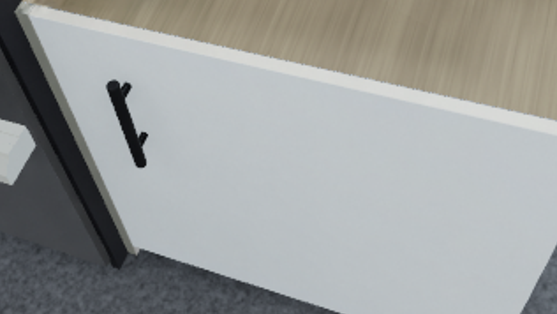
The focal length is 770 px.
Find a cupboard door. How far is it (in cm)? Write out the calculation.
Position in the image: (307, 221)
Edge pixels: (86, 144), (555, 248)
Size in pixels = sqrt((555 - 86)^2 + (248 - 144)^2) = 480 px
Actual size: about 45.8 cm
Distance from the camera = focal length * actual size / size in pixels = 770 * 45.8 / 480 = 73.5 cm
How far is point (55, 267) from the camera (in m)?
1.04
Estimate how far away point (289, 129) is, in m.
0.64
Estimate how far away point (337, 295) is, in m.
0.88
